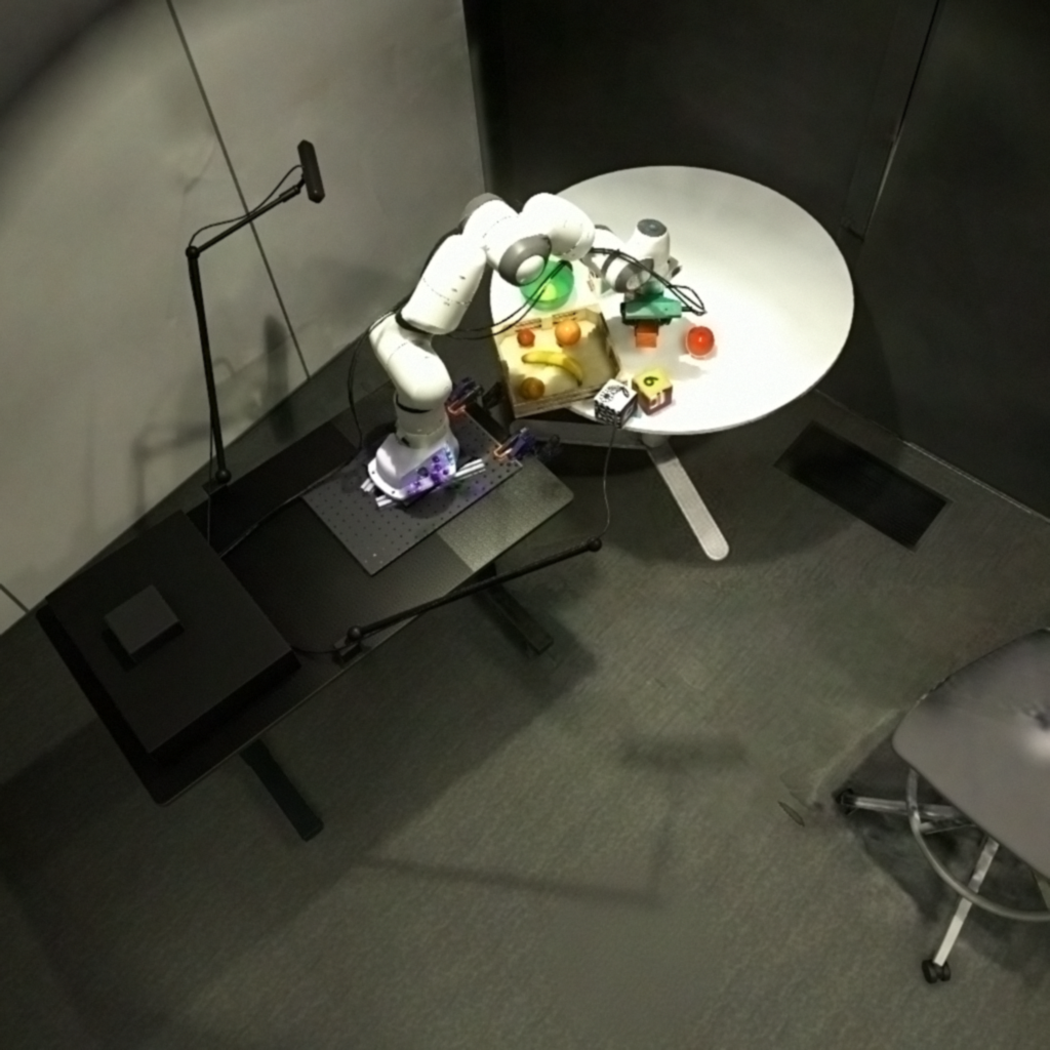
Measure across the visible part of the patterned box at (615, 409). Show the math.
True size ≈ 10.7 cm
Endpoints: (608, 424), (628, 387)
Apparent size = √((628 − 608)² + (424 − 387)²) = 42 px
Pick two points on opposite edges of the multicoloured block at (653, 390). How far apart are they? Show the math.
True size ≈ 10.4 cm
Endpoints: (644, 372), (662, 408)
Apparent size = √((662 − 644)² + (408 − 372)²) = 40 px
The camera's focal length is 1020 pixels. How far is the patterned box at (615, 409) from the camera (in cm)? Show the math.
Distance = focal length × true size / apparent size = 1020 × 10.7 / 42 = 259.9 cm
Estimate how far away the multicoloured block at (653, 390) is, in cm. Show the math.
Distance = focal length × true size / apparent size = 1020 × 10.4 / 40 = 265.2 cm
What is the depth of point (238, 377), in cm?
339.2
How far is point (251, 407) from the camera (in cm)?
352.7
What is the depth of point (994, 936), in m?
2.598
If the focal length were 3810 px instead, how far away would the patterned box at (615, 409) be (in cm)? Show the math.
Distance = focal length × true size / apparent size = 3810 × 10.7 / 42 = 970.6 cm
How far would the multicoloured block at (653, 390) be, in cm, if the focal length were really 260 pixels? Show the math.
Distance = focal length × true size / apparent size = 260 × 10.4 / 40 = 67.6 cm
